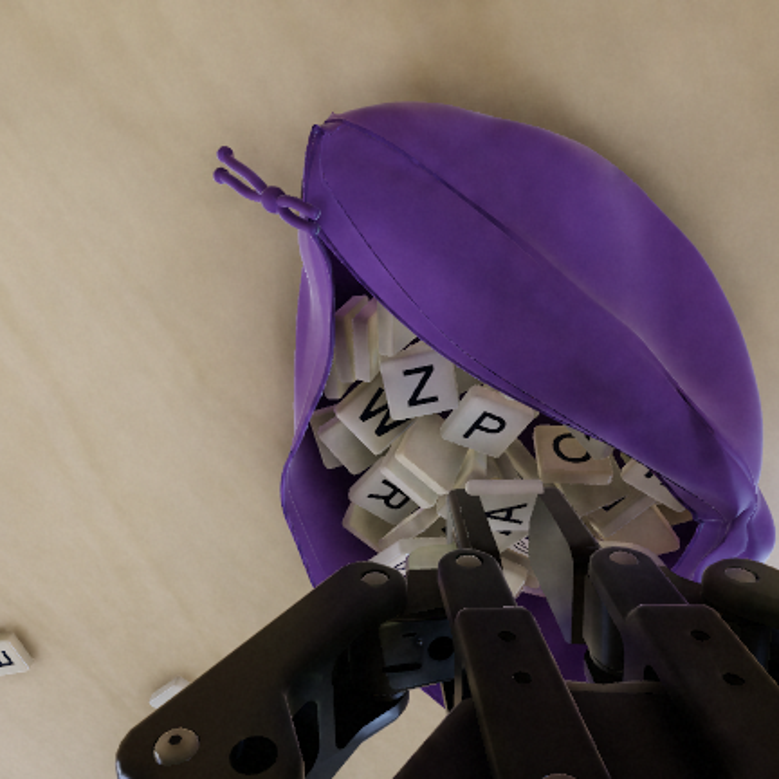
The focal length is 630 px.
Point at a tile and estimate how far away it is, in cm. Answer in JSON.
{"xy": [428, 388], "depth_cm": 17.0}
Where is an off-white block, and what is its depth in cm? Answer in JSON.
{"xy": [500, 498], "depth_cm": 15.9}
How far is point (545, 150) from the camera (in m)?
0.127
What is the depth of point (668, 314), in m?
0.146
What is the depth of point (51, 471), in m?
0.215
